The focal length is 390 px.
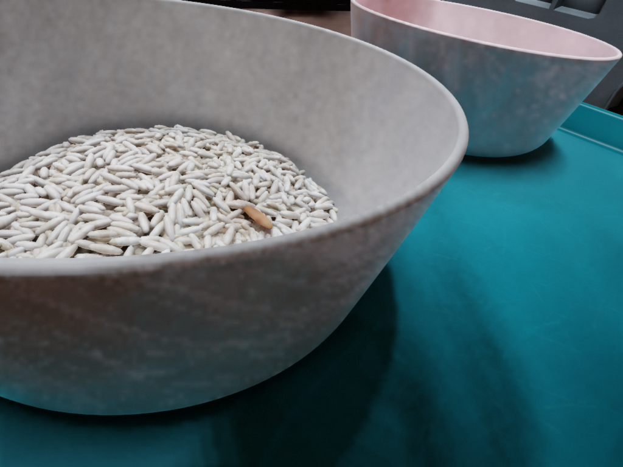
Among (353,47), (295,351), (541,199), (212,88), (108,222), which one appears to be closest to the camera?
(295,351)

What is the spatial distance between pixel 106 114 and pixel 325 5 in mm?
421

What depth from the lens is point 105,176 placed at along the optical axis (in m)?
0.094

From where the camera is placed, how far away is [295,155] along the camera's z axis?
0.430 ft

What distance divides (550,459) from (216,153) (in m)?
0.108

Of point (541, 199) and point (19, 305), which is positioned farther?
point (541, 199)

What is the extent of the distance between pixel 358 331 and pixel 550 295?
0.196ft

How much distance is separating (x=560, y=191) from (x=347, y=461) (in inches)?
5.75

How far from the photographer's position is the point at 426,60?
146 millimetres

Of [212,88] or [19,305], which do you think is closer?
[19,305]

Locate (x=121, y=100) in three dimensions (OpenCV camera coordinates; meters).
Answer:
(-0.060, -0.042, 0.124)

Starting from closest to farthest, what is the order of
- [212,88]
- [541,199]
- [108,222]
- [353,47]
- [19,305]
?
[19,305], [108,222], [353,47], [212,88], [541,199]

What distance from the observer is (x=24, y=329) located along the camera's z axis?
36 millimetres

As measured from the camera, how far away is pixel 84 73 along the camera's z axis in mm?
116

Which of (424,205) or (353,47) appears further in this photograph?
(353,47)

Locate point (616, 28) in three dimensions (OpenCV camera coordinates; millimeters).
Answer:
(192, -129, 245)

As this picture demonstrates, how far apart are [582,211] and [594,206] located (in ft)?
0.033

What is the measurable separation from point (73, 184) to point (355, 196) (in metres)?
0.072

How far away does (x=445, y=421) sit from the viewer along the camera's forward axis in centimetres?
7.7

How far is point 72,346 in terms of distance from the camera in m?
0.040

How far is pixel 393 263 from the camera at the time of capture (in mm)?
111

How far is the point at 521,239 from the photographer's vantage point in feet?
0.427

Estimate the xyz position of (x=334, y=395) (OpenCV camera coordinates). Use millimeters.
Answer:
(5, 32, 78)
